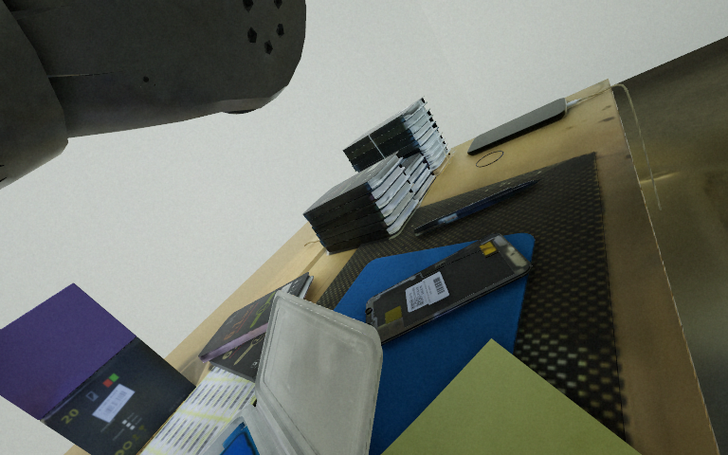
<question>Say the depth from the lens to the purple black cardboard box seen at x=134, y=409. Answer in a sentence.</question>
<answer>The camera is 341 mm from the purple black cardboard box seen at x=134, y=409.</answer>
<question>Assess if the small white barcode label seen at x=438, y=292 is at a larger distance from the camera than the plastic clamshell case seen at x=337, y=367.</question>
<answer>yes</answer>
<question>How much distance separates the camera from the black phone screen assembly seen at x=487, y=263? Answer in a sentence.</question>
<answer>That's 244 mm.</answer>
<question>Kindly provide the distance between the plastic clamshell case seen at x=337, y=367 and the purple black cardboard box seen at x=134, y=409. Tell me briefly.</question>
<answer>approx 324 mm</answer>
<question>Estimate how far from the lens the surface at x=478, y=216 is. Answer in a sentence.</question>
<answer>I'd estimate 330 mm.</answer>
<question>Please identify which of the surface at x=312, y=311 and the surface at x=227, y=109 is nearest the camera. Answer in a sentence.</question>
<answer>That's the surface at x=227, y=109.</answer>
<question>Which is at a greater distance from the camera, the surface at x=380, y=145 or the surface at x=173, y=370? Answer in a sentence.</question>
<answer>The farther one is the surface at x=380, y=145.</answer>
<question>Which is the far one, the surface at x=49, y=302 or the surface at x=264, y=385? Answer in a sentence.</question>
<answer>The surface at x=49, y=302, it's more distant.</answer>
